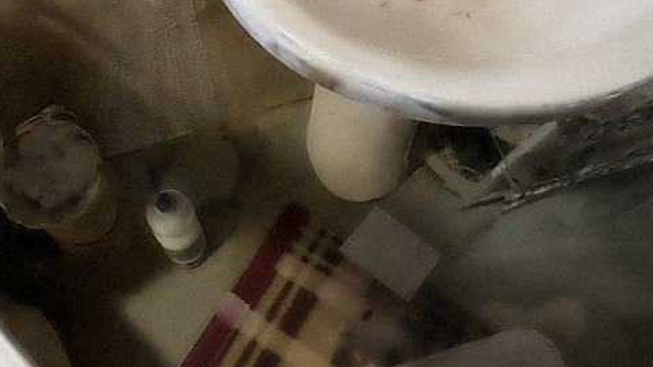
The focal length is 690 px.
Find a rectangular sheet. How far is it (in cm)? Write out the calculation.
Position in the image: (381, 247)
Edges: (357, 227), (425, 278)
Size in pixels = √((425 − 357)² + (278 − 227)²) = 85 px
Real size ≈ 14.9 cm
Distance = focal length × real size ÷ size in pixels = 690 × 14.9 ÷ 85 = 121.0 cm
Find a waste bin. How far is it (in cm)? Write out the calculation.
Position in the image: (73, 194)
Edges: (45, 227), (77, 126)
Size in pixels = √((77 − 45)² + (227 − 126)²) = 106 px
Real size ≈ 16.9 cm
Distance = focal length × real size ÷ size in pixels = 690 × 16.9 ÷ 106 = 110.0 cm
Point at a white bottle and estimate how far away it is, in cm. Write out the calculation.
Position in the image: (186, 245)
Edges: (154, 235), (197, 218)
Size in pixels = √((197 − 154)² + (235 − 218)²) = 46 px
Real size ≈ 7.3 cm
Distance = focal length × real size ÷ size in pixels = 690 × 7.3 ÷ 46 = 109.5 cm
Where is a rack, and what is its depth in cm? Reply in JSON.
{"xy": [534, 187], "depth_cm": 116.5}
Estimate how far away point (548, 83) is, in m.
0.459
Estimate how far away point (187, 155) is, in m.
1.356
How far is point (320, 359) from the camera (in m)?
1.196
